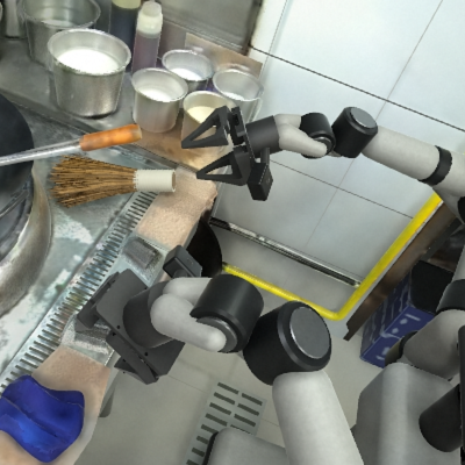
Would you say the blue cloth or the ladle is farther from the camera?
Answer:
The ladle.
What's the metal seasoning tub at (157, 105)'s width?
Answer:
4.1 inches.
